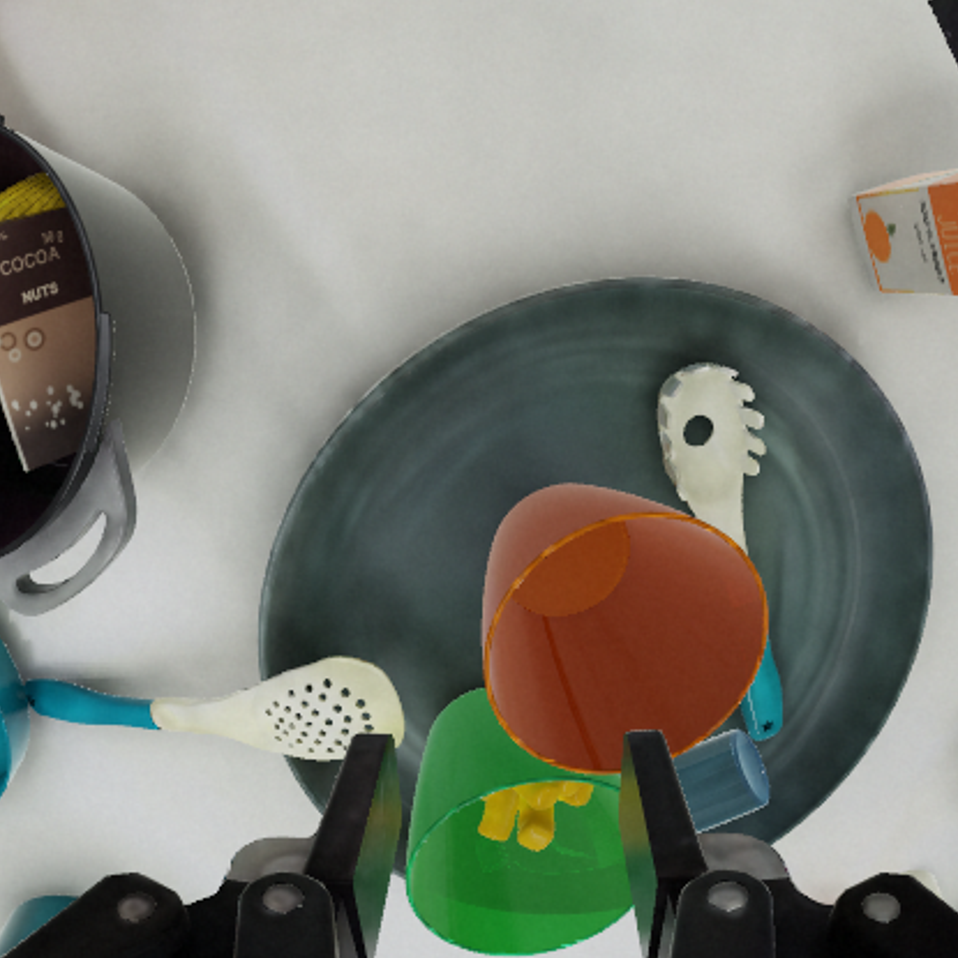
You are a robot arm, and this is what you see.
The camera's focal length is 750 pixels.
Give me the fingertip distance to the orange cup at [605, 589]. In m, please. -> ~0.147 m
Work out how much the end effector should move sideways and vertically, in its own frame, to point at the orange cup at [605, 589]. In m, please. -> right 0.034 m; down 0.027 m
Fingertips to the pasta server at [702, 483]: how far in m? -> ~0.161 m
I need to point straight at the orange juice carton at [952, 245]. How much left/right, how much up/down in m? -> right 0.147 m; up 0.100 m
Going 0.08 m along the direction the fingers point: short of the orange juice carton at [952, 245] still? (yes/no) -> yes
